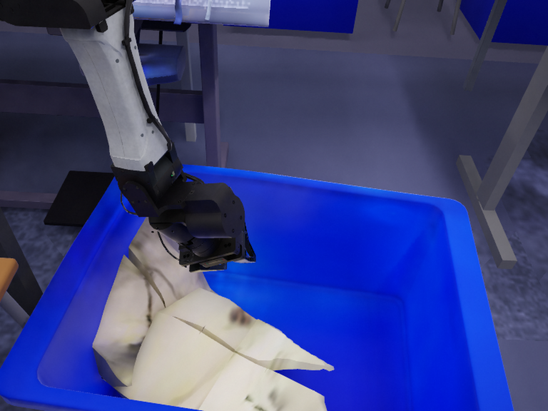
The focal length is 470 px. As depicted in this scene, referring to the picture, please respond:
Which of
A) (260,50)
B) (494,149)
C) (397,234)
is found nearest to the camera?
(397,234)

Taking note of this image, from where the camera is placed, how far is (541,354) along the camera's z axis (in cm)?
122.0

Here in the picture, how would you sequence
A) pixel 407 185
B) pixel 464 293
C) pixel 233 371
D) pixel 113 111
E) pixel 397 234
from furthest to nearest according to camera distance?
pixel 407 185 > pixel 397 234 > pixel 233 371 > pixel 464 293 > pixel 113 111

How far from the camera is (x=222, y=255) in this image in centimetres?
70.2

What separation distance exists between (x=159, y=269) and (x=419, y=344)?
0.606 m

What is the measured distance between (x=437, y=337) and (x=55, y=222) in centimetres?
106.6

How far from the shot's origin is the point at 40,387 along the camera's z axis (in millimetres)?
694

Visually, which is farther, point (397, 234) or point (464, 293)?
point (397, 234)

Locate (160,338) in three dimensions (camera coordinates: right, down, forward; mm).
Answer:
(-237, 278, 984)

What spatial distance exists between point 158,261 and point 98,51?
0.670 m

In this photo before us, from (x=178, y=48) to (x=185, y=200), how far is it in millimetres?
491

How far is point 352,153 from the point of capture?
178.7cm

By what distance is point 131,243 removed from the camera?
41.23 inches

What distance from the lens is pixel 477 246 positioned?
4.856 feet

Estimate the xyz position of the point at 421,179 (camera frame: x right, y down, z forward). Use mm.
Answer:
(533, -94, 1700)

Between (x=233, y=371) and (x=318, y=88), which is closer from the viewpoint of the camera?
(x=233, y=371)

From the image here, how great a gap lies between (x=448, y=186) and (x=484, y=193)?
6.26 inches

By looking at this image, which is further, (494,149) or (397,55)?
(397,55)

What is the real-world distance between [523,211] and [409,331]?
759 mm

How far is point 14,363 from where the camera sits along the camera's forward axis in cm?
71.8

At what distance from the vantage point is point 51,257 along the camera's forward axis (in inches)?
53.67

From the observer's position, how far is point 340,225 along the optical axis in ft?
3.624

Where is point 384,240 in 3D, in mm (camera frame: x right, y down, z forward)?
(261, 82, 1115)
